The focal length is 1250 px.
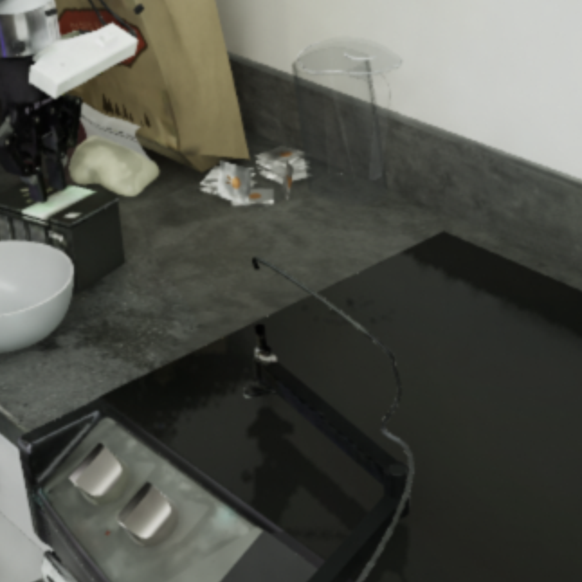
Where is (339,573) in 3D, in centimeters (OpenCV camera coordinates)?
(3.8, 22.3, 97.3)

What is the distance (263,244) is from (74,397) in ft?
1.220

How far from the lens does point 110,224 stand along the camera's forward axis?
1460 millimetres

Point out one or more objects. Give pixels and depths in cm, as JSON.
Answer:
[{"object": "clear jug", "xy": [354, 136], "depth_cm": 157.4}]

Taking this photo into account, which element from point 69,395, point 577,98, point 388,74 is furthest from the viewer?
point 388,74

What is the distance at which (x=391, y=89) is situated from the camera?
162.0cm

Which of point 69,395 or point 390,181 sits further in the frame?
point 390,181

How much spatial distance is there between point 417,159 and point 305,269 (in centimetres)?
23.5

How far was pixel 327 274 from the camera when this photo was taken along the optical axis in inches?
57.64

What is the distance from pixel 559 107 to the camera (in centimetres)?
142.5

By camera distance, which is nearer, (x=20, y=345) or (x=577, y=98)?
(x=20, y=345)

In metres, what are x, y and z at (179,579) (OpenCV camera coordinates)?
(-0.096, 0.248, 1.059)

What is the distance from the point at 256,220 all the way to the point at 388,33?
0.936ft

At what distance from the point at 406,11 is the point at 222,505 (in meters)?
0.731

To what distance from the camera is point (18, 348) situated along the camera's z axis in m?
1.323

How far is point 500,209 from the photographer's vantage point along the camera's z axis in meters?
1.520

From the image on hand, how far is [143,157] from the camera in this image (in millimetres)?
1696

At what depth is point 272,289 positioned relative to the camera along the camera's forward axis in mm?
1438
